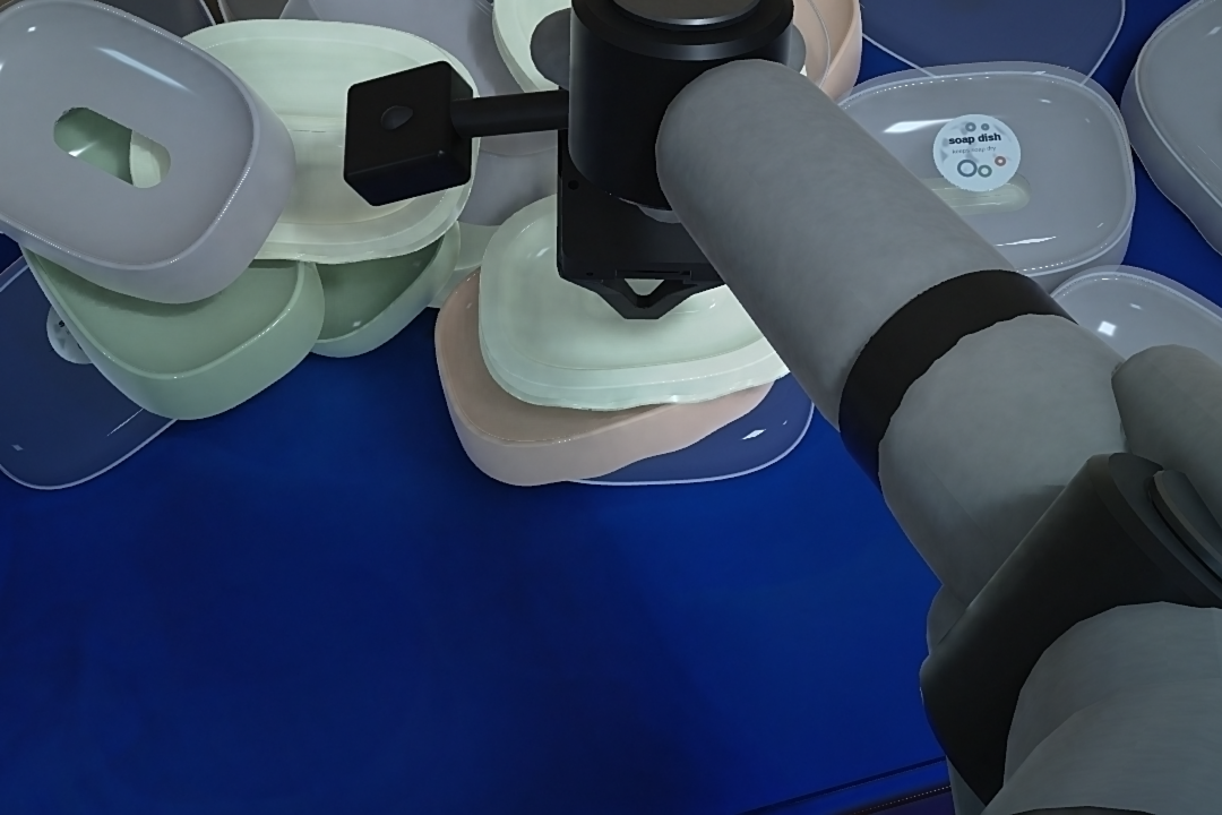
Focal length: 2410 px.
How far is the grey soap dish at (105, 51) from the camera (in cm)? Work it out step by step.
Actual span ≈ 9.9 cm
Opposite edges: (63, 267), (178, 37)
Apparent span = sqrt((178 - 63)^2 + (267 - 37)^2) = 257 px
Depth = focal length * actual span / apparent span = 2410 * 9.9 / 257 = 92.8 cm
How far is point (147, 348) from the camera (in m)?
0.942
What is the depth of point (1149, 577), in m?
0.453
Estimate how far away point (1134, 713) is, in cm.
38.6
